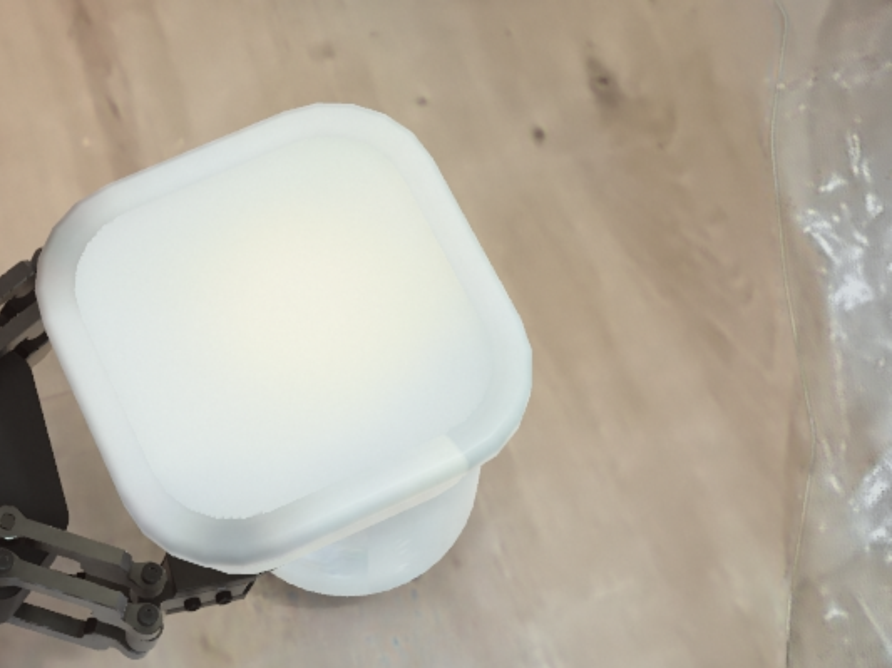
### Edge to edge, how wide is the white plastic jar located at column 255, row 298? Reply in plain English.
About 12.1 cm across.

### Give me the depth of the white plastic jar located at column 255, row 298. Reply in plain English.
Around 60.6 cm.

